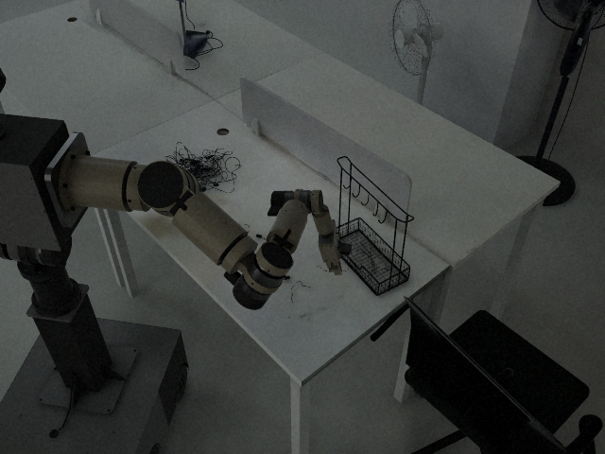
**What depth would a depth sensor at the camera report for the white divider panel at (128, 13) in m?**
2.72 m

**What is the direct line distance between pixel (156, 235) and the standing fan at (560, 195) in m?**
2.17 m

**The standing fan at (560, 195) is how far from the camera in m?**
3.19 m

**What depth would a depth sensor at the camera report for the dark wedge-shaped gadget at (196, 46) in m?**
2.81 m

**How far is pixel (576, 354) from me, looking through this camera in m?**
2.54 m

**Camera-wise, the mesh office chair at (535, 416) or pixel (110, 265), which is closer?**
the mesh office chair at (535, 416)

